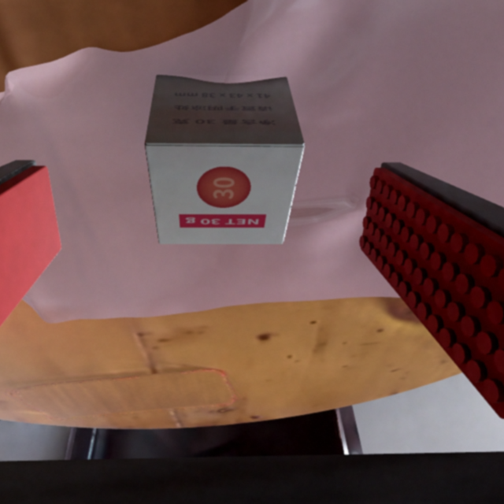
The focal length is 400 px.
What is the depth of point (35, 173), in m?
0.086
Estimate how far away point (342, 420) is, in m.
0.571
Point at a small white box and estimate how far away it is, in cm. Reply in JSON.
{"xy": [249, 168], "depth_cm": 11.2}
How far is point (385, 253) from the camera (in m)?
0.089
